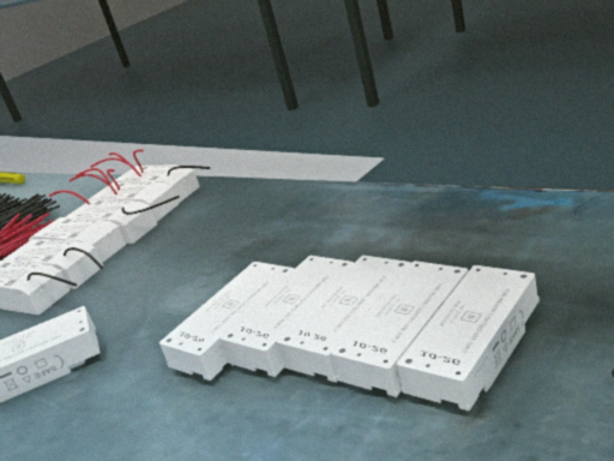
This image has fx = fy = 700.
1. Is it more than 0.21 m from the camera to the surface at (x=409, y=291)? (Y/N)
Y
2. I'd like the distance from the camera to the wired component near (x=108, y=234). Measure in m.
0.615 m
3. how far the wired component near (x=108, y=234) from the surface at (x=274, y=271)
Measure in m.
0.210 m
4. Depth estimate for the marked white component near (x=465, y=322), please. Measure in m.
0.372 m
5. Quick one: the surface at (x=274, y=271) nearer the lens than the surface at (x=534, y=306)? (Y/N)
N
